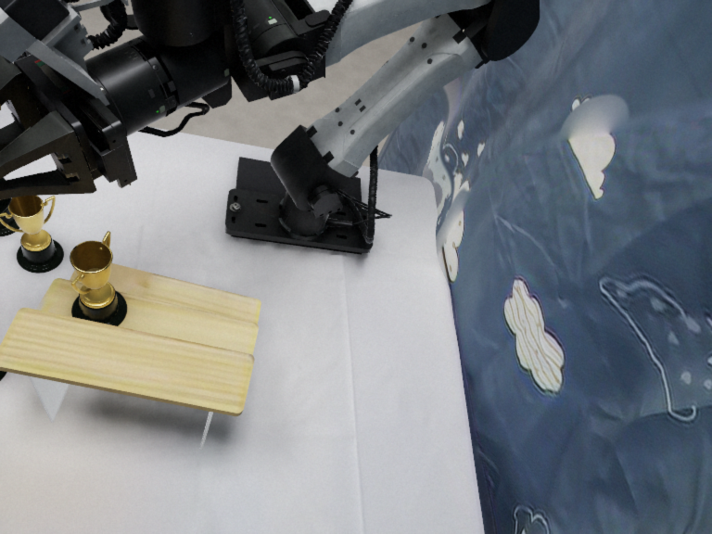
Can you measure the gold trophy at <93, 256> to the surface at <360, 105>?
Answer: ~310 millimetres
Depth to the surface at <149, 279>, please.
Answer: ~610 millimetres
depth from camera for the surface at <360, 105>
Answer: ~604 millimetres
